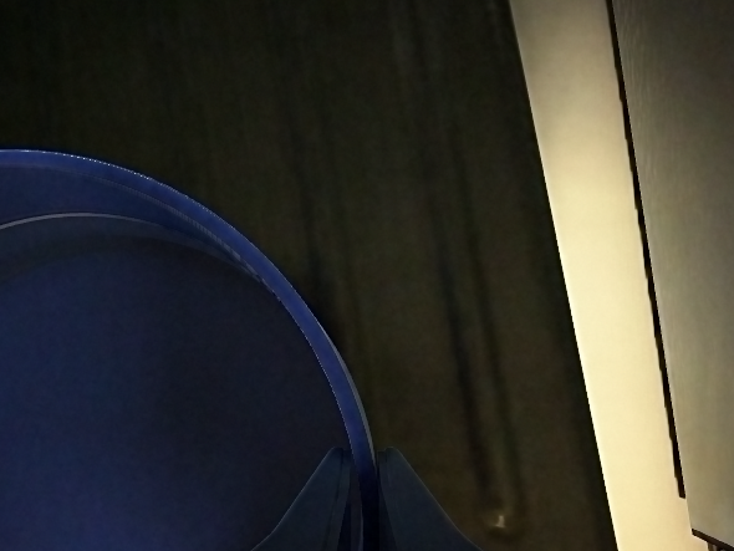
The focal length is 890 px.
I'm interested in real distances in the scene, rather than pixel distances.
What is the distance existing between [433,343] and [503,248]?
2.7cm

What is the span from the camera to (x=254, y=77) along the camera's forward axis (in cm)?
20.8

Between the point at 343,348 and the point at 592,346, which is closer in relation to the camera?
the point at 343,348

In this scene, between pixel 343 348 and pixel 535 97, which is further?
pixel 535 97

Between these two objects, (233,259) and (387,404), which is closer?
(233,259)

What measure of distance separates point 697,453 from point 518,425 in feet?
0.740

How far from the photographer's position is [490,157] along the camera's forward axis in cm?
20.2

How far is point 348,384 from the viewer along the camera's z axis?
0.117 metres

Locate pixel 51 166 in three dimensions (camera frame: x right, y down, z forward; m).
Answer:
(-0.044, -0.015, 0.124)

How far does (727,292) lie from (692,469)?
0.103 m

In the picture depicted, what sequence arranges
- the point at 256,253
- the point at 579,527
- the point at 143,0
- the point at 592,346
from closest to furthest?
the point at 256,253 < the point at 579,527 < the point at 143,0 < the point at 592,346

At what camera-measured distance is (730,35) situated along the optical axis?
0.990ft

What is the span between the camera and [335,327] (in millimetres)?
198

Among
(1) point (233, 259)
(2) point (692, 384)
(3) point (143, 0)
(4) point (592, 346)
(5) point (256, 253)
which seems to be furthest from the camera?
(4) point (592, 346)

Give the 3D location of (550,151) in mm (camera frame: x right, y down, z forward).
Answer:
(95, -65, 461)

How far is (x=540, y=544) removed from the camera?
190 millimetres

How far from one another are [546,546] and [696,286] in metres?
0.206

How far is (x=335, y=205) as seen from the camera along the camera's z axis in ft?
0.663

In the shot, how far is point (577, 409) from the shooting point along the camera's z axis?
0.194 metres

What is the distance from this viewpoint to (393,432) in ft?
0.640

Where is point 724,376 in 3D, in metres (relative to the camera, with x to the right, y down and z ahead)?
(0.138, 0.039, 0.343)

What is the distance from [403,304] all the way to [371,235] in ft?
0.057

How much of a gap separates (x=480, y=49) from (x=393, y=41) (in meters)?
0.020
